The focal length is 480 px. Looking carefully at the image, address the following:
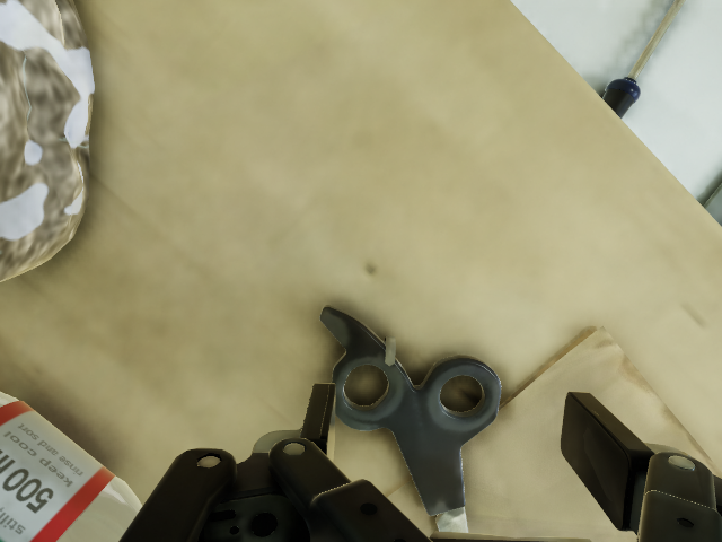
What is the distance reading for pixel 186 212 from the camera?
16.5 cm

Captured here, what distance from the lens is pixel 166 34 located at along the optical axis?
15.4cm

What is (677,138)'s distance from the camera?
0.352 m

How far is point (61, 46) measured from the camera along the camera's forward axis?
0.441 ft

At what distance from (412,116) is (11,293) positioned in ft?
0.513

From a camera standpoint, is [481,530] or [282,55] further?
[481,530]

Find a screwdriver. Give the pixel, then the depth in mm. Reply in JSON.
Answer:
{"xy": [621, 102], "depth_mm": 324}

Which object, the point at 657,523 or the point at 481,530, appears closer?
the point at 657,523

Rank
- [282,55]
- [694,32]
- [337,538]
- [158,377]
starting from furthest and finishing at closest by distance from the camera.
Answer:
1. [694,32]
2. [158,377]
3. [282,55]
4. [337,538]

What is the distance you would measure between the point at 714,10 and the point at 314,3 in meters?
0.331

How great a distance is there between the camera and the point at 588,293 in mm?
173

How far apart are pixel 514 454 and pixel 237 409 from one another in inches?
4.20

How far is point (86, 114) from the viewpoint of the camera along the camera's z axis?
14.5 cm

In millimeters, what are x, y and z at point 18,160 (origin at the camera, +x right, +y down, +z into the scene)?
(-88, -28, 119)

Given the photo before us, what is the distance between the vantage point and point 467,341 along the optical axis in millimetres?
176

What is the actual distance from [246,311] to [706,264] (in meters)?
0.164

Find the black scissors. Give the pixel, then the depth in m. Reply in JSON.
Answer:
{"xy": [402, 407], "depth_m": 0.173}

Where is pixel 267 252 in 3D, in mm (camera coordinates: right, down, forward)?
(-33, -7, 168)

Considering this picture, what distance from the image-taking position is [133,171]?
0.530 ft
